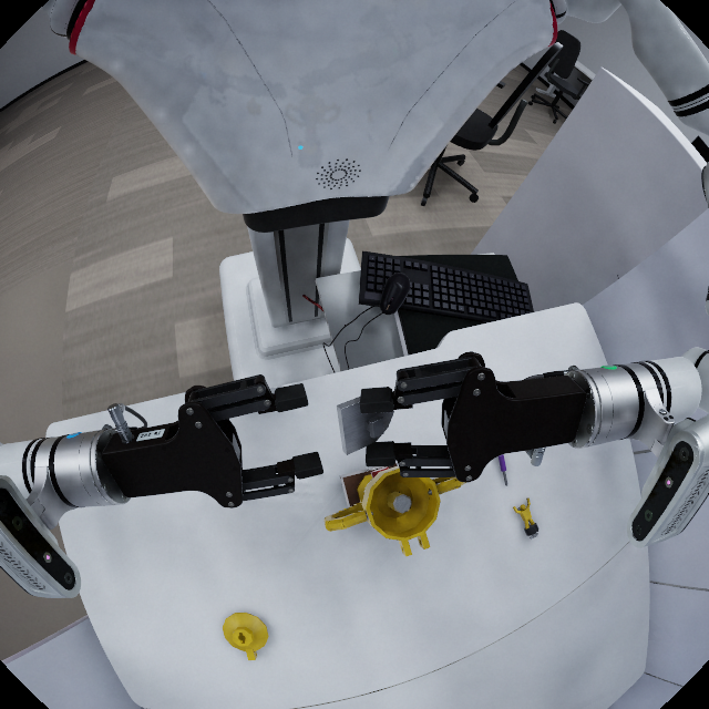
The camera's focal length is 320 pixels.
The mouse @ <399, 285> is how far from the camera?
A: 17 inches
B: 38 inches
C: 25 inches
C: 25 inches
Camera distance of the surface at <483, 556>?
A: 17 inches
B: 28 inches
A: 17 inches
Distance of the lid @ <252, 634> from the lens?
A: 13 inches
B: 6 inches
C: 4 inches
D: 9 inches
A: 13 inches
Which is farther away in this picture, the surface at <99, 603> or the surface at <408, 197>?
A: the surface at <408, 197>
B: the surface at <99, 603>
A: the surface at <408, 197>
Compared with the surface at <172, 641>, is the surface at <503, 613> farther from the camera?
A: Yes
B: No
A: Yes
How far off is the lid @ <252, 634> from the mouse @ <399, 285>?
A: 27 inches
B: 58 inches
A: 27 inches
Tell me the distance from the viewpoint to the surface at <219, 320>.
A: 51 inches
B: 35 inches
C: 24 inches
A: 51 inches
